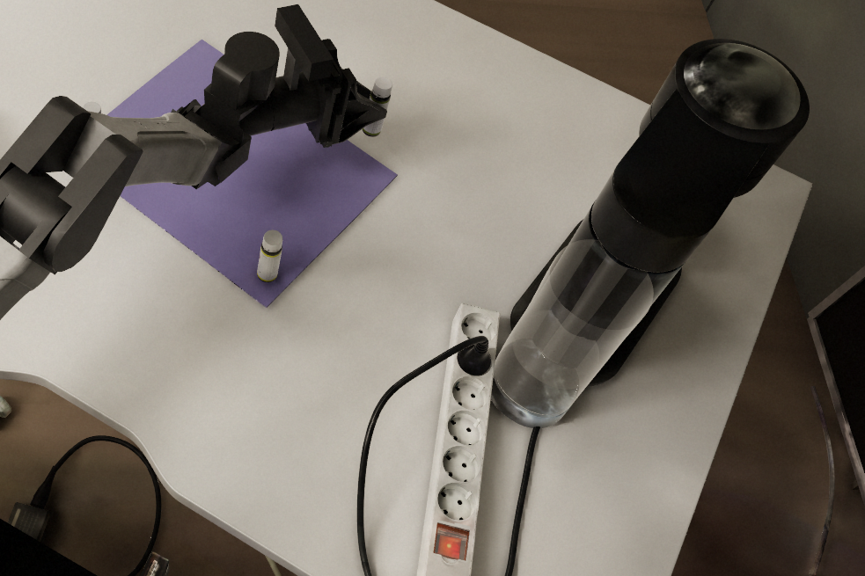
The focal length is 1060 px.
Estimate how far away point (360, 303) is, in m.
1.223
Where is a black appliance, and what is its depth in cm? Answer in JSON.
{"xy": [697, 164], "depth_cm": 100.7}
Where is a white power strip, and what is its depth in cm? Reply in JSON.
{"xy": [456, 456], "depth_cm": 110.4}
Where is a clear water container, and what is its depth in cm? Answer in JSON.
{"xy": [527, 370], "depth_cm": 108.1}
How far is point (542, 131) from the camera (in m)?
1.403
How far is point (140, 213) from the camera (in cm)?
125.7
